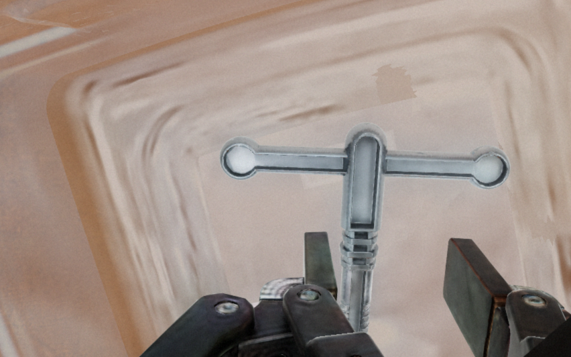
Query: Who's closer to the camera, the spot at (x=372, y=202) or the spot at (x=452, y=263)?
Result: the spot at (x=452, y=263)
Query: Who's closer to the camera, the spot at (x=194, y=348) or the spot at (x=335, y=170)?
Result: the spot at (x=194, y=348)
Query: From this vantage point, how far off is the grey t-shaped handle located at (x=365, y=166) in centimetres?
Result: 21.1 centimetres
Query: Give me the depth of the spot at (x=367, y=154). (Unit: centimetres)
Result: 20.9 centimetres
